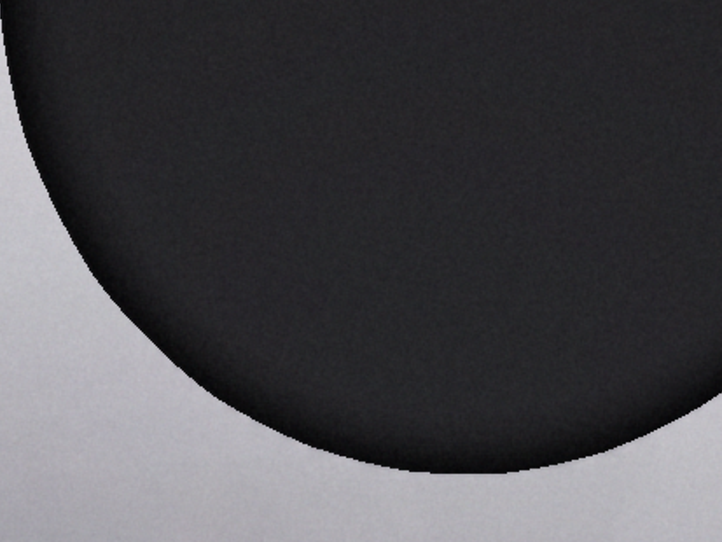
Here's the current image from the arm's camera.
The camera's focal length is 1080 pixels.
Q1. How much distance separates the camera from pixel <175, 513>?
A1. 19 mm

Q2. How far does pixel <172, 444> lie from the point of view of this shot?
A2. 18 mm

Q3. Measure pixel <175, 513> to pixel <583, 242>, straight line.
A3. 8 mm

